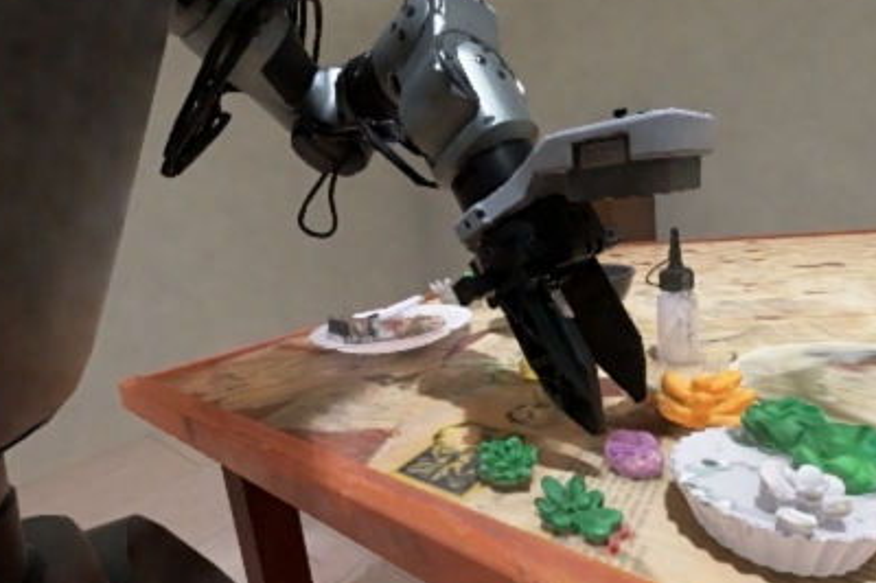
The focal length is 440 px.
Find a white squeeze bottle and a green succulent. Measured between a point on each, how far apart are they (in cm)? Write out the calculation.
White squeeze bottle: at (671, 332), depth ≈ 31.7 cm
Green succulent: at (579, 516), depth ≈ 16.8 cm
Offset across the image ≈ 12.3 cm
Depth offset = 31.7 - 16.8 = 14.9 cm
Distance = √(offset across the image² + depth offset²) = √(12.3² + 14.9²) = 19.3 cm
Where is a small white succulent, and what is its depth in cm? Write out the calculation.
Position in the image: (793, 498)
Opposite edges: (775, 501), (834, 475)
Span in the image = √((834 - 775)² + (501 - 475)²) = 64 px
Physical span ≈ 2.1 cm
Depth = focal length × physical span / span in the image = 440 × 2.1 / 64 = 14.4 cm
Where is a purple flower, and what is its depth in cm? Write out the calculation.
Position in the image: (629, 461)
Opposite edges: (607, 453), (663, 453)
Span in the image = 663 - 607 = 56 px
Physical span ≈ 2.4 cm
Depth = focal length × physical span / span in the image = 440 × 2.4 / 56 = 18.9 cm
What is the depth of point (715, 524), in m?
0.149
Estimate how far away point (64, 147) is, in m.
0.095
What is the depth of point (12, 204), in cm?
8.2
